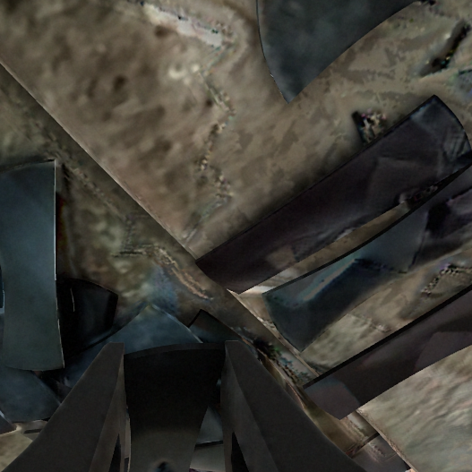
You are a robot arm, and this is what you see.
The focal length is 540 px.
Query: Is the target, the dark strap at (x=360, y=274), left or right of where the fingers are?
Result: right
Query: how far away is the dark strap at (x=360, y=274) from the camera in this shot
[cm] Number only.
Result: 12.3
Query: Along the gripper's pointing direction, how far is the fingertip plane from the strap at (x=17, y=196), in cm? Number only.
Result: 3.9
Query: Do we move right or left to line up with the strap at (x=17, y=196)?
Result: left
